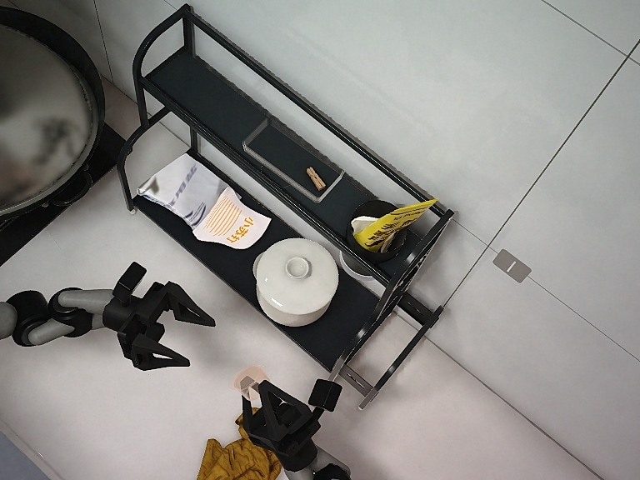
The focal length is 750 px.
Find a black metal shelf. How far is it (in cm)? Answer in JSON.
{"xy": [357, 317], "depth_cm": 133.7}
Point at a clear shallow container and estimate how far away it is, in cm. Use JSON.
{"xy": [272, 147], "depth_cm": 110.7}
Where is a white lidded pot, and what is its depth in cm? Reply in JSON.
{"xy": [306, 270], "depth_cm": 124.5}
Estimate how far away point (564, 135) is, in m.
0.781
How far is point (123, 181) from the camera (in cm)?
129.8
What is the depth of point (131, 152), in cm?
147.4
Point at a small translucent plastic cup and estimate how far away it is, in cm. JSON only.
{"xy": [245, 383], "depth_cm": 103.4}
